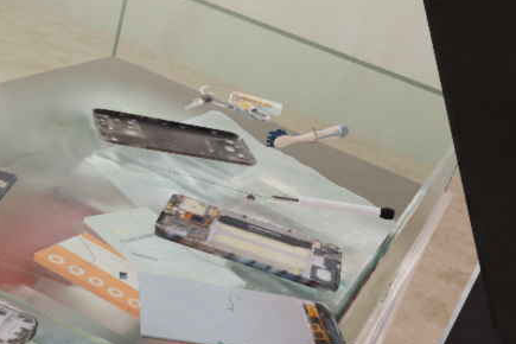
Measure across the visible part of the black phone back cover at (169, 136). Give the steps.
Physical size ~ 14.9 cm
Edge pixels: (95, 124), (250, 151)
Size in the image = sqrt((250 - 95)**2 + (151 - 124)**2) = 157 px
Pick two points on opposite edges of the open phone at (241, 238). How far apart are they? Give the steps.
Physical size ~ 13.9 cm
Edge pixels: (161, 212), (340, 272)
Size in the image = sqrt((340 - 161)**2 + (272 - 212)**2) = 189 px
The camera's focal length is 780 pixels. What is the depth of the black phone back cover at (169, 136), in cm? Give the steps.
Depth = focal length * physical size / size in the image = 780 * 14.9 / 157 = 74.0 cm
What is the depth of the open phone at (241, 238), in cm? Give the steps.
Depth = focal length * physical size / size in the image = 780 * 13.9 / 189 = 57.4 cm
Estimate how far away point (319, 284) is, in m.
0.547
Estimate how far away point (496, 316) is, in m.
0.208
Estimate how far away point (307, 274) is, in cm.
56.0
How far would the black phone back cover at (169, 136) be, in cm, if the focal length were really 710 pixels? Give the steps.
Depth = focal length * physical size / size in the image = 710 * 14.9 / 157 = 67.4 cm
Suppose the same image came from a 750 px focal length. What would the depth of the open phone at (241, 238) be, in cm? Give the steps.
Depth = focal length * physical size / size in the image = 750 * 13.9 / 189 = 55.2 cm
